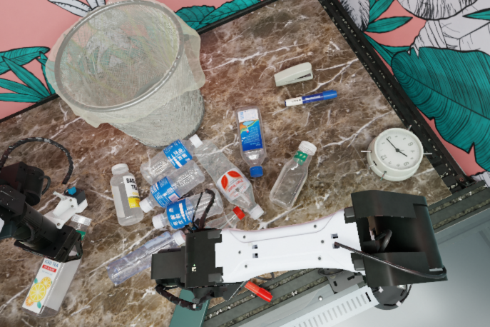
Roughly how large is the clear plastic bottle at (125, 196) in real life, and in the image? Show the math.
Real size ≈ 14.4 cm
Edge pixels: (119, 167), (132, 224)
Size in the image = √((132 − 119)² + (224 − 167)²) = 58 px
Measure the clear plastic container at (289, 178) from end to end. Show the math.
Real size ≈ 15.1 cm
Edge pixels: (278, 205), (307, 147)
Size in the image = √((307 − 278)² + (205 − 147)²) = 65 px
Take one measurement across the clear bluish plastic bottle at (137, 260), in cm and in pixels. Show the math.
Real size ≈ 16.0 cm
Edge pixels: (109, 277), (174, 239)
Size in the image = √((174 − 109)² + (277 − 239)²) = 75 px
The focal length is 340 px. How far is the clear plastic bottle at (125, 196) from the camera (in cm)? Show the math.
Distance from the camera = focal length × real size / size in the image = 340 × 14.4 / 58 = 84.4 cm
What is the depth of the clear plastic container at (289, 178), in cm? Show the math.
Distance from the camera = focal length × real size / size in the image = 340 × 15.1 / 65 = 79.0 cm
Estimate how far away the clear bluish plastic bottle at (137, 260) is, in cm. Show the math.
Distance from the camera = focal length × real size / size in the image = 340 × 16.0 / 75 = 72.5 cm
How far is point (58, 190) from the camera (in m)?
0.906
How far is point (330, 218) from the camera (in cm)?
36.2
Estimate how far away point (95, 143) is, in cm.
94.3
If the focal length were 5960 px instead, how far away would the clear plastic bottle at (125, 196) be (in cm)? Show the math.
Distance from the camera = focal length × real size / size in the image = 5960 × 14.4 / 58 = 1479.7 cm
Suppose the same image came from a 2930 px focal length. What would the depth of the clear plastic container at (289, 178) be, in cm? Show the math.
Distance from the camera = focal length × real size / size in the image = 2930 × 15.1 / 65 = 680.7 cm
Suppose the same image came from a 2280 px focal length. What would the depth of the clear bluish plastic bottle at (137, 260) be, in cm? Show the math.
Distance from the camera = focal length × real size / size in the image = 2280 × 16.0 / 75 = 486.4 cm
